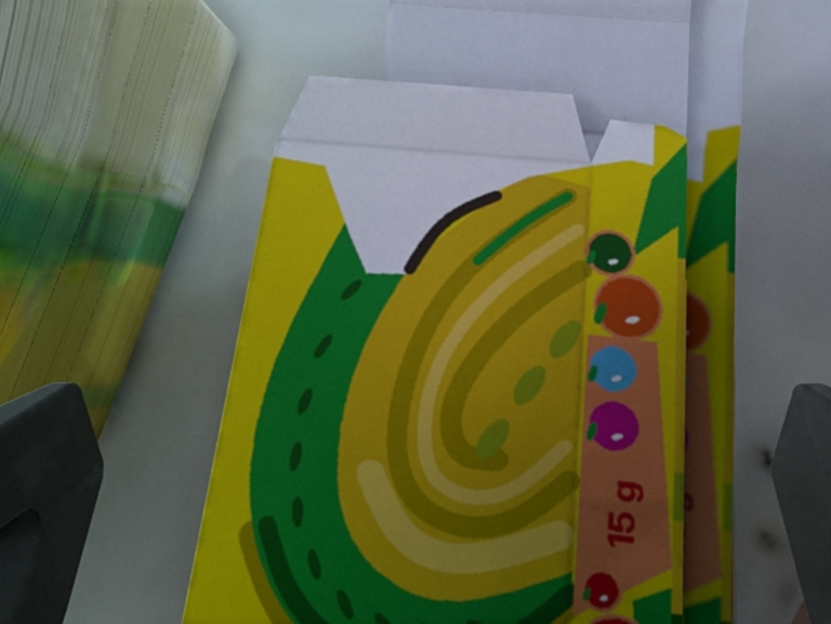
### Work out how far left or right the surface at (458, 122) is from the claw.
Right 0.003 m

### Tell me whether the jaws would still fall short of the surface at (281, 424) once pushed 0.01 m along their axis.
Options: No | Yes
Yes

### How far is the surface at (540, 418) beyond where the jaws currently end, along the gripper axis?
0.020 m

